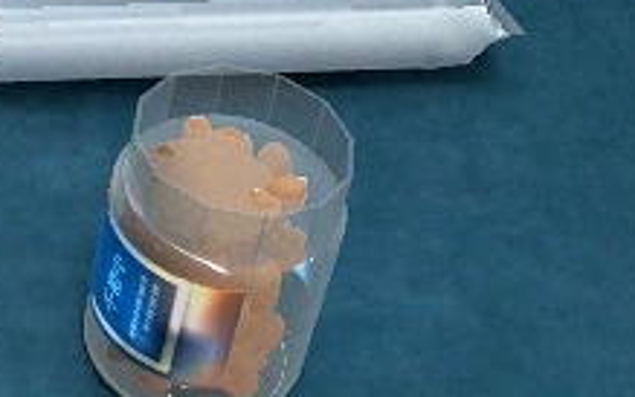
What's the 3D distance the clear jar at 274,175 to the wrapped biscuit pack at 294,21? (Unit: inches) That's roughly 4.9 inches.
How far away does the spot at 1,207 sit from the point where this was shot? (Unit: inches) 23.8 inches from the camera.
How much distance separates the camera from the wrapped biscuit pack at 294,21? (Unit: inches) 25.8 inches from the camera.
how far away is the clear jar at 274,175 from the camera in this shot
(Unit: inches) Maybe 21.3 inches.
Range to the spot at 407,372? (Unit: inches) Close to 23.2 inches.
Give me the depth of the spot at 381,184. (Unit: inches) That's 25.6 inches.
